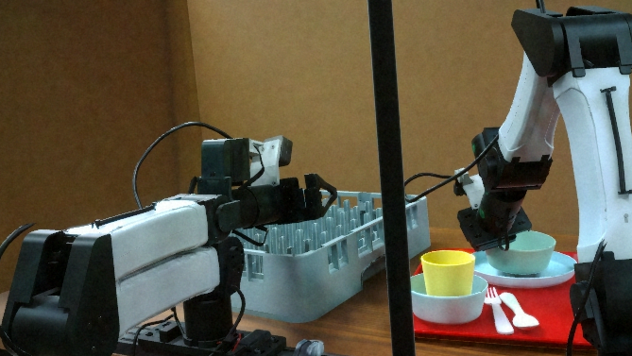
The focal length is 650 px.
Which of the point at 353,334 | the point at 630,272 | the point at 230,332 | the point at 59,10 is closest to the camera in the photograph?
the point at 630,272

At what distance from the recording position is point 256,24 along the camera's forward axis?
164.6 centimetres

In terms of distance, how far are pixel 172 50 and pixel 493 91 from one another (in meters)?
0.81

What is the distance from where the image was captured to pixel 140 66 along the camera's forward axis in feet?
5.11

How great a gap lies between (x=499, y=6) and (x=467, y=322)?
74.8cm

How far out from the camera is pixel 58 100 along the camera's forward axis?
1.33 metres

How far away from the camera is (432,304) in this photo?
91.3 cm

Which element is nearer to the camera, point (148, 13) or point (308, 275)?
point (308, 275)

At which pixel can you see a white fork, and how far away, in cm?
(502,328), 89.5 cm

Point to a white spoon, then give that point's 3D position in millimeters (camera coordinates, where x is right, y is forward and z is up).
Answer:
[522, 321], at (288, 913, -200)

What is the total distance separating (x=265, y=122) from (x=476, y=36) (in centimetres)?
57.3

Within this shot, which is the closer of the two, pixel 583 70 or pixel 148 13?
pixel 583 70

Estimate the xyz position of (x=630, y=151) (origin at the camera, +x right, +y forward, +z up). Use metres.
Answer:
(0.312, 0.649, 0.026)

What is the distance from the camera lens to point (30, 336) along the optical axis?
1.982ft

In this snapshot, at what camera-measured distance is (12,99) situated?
1232mm

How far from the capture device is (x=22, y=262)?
2.075 ft

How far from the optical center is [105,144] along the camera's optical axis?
1450 millimetres

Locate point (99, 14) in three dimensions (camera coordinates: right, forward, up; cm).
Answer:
(-48.1, 143.9, 36.3)

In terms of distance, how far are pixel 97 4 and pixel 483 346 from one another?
1090 millimetres
